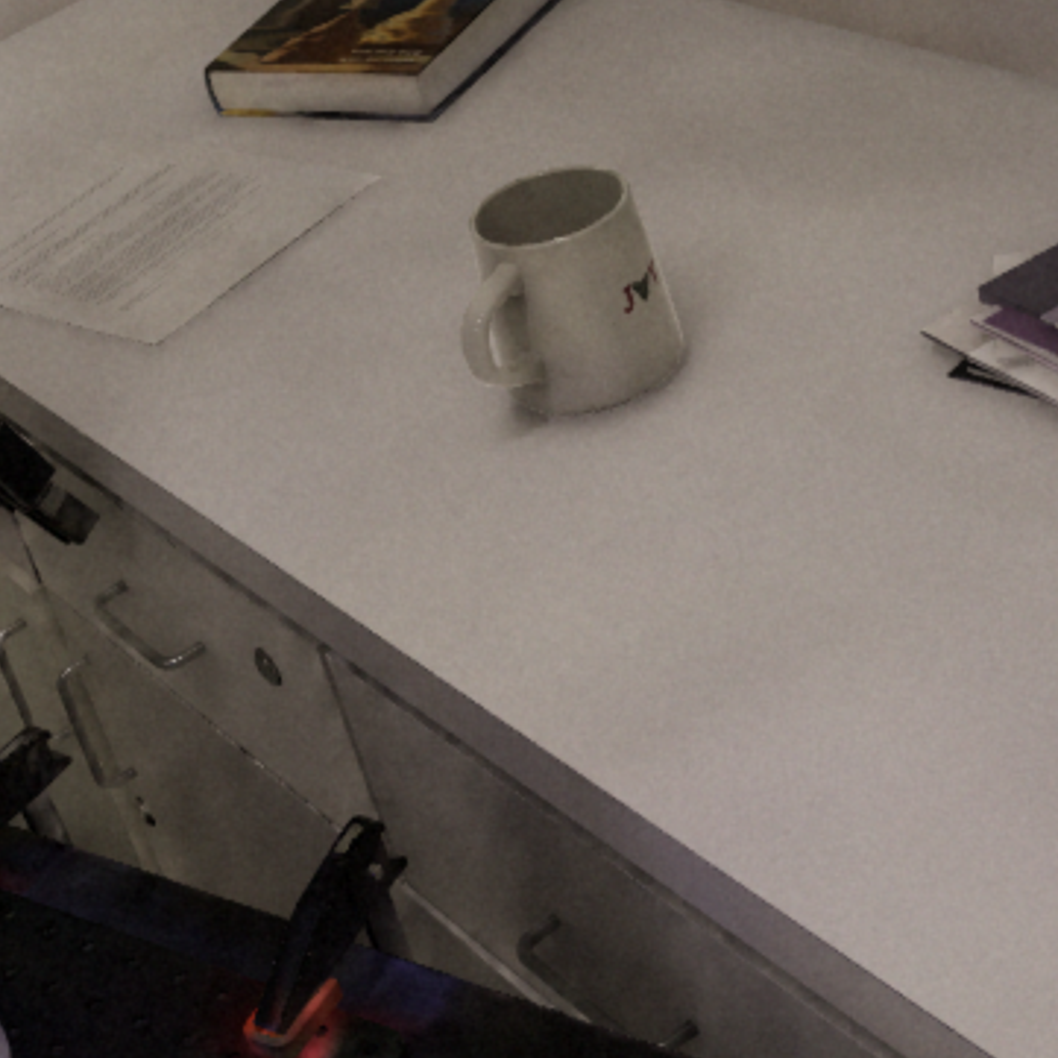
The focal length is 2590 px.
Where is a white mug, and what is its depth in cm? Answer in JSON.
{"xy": [564, 224], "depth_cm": 144.3}
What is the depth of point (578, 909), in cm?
122.0
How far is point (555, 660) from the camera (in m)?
1.218
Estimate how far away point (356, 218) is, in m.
1.690
